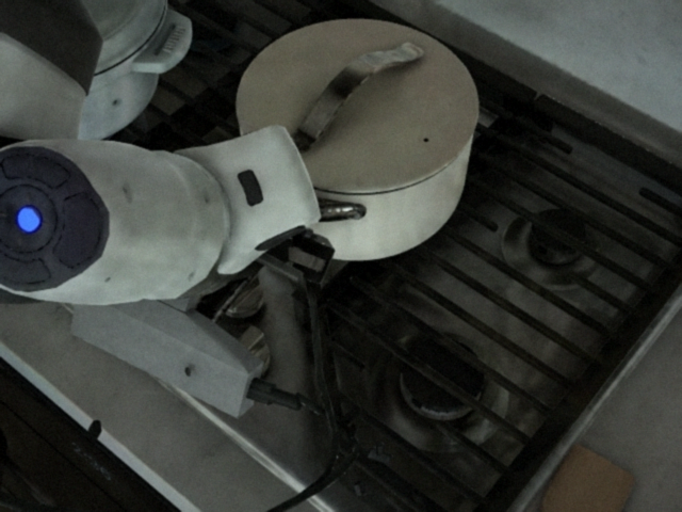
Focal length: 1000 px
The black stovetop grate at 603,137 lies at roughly 1.058 metres from the camera.
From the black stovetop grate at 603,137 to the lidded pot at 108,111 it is 0.513 metres.
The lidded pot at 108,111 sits 0.988 metres from the camera.
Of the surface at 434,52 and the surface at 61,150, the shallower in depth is the surface at 61,150.
